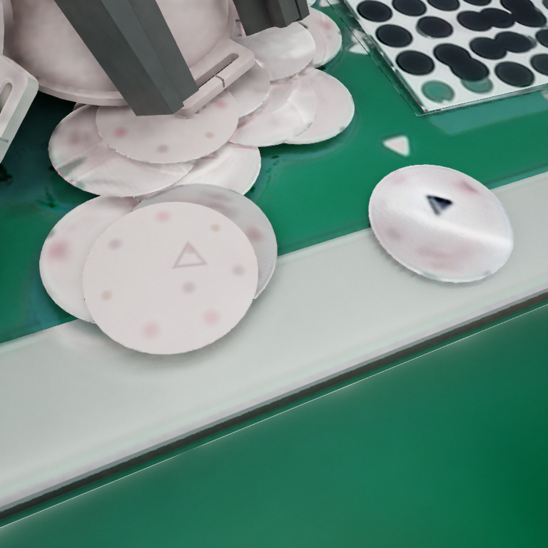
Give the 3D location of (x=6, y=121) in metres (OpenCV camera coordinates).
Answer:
(-0.076, -0.044, 0.117)

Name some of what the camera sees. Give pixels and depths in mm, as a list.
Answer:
- label (422, 218): 141 mm
- pale pink round disc (159, 272): 118 mm

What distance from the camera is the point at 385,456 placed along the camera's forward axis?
111 mm

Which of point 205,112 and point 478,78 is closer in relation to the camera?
point 205,112

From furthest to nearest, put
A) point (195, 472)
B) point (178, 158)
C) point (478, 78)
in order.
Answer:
point (478, 78) > point (178, 158) > point (195, 472)

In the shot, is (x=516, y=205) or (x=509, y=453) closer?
(x=509, y=453)

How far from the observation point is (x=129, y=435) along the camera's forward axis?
106mm

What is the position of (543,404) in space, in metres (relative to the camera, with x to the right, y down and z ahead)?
(0.079, 0.038, 0.120)

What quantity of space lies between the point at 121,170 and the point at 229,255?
0.048 metres

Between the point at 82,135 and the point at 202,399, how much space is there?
9.9 cm

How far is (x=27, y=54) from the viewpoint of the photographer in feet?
0.440

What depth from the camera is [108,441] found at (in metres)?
0.105

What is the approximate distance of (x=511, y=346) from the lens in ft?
0.420

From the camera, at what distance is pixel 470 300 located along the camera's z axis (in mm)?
130

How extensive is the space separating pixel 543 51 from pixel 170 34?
0.583ft

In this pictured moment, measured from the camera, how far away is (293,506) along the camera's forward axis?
0.104 m

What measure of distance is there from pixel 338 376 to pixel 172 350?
0.051 m

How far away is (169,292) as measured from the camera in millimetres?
115
